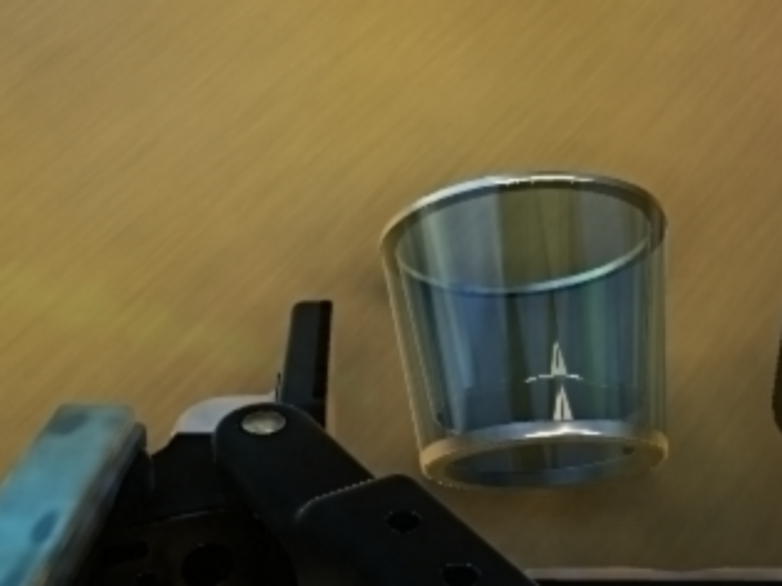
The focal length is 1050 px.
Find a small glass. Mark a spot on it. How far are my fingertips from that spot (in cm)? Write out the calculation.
Where the fingertips would meet: pixel (551, 334), depth ≈ 17.2 cm
Small glass: pixel (569, 383), depth ≈ 15.2 cm
Ahead = object depth − fingertip depth = 15.2 − 17.2 = -2.0 cm
Right of the fingertips ≈ -0.1 cm
Down from the fingertips ≈ 0.6 cm
Total distance = √(ahead² + right² + down²) = √((-2.0)² + (-0.1)² + 0.6²) = 2.1 cm
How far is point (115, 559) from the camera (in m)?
0.113
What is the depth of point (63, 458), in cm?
10.7
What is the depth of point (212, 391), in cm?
19.6
